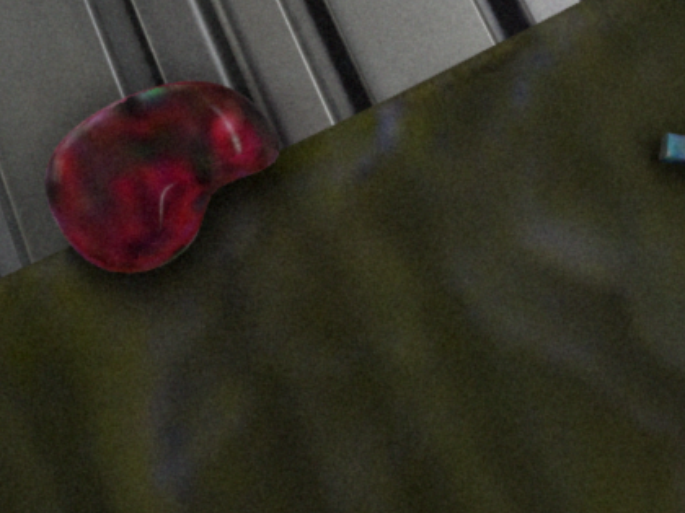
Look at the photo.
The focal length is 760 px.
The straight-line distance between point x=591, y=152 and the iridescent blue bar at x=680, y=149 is 1.9 centimeters.
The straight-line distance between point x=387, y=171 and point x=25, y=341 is 8.3 centimeters.
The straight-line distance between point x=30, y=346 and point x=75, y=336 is 1.0 centimeters.
